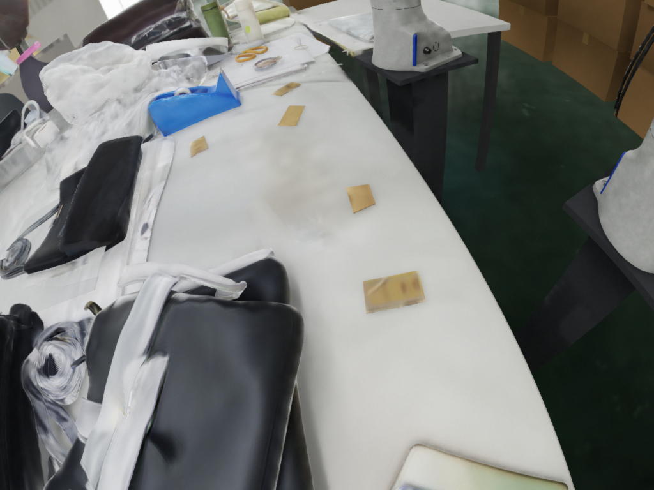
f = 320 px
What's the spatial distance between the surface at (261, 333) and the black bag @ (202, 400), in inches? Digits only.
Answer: 2.9
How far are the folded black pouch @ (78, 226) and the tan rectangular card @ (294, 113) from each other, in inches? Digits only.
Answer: 18.1
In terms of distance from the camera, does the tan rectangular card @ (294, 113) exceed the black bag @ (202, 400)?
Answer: Yes
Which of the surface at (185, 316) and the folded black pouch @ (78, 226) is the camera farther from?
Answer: folded black pouch @ (78, 226)
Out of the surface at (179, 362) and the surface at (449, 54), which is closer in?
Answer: surface at (179, 362)
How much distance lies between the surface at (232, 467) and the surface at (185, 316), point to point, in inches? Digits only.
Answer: 5.1
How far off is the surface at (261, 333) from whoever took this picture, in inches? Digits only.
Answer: 9.7
